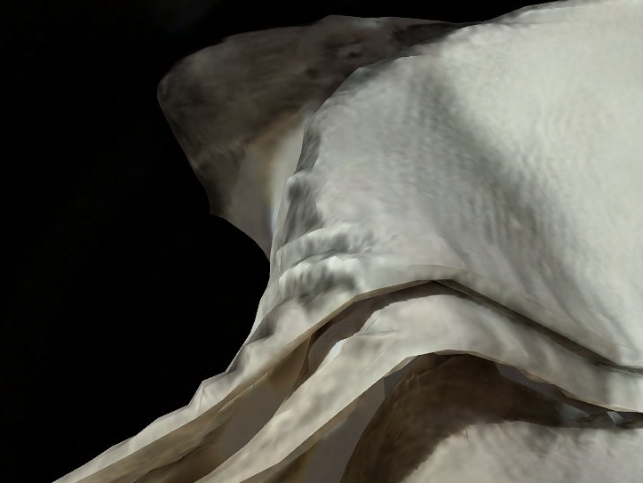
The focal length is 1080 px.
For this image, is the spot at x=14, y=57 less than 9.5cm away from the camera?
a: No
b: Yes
a
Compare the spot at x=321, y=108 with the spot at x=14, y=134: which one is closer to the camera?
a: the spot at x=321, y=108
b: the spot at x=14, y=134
a
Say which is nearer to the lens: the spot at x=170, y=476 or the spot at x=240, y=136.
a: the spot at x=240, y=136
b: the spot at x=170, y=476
b
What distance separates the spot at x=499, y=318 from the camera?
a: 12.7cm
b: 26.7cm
a
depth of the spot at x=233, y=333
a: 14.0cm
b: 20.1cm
b
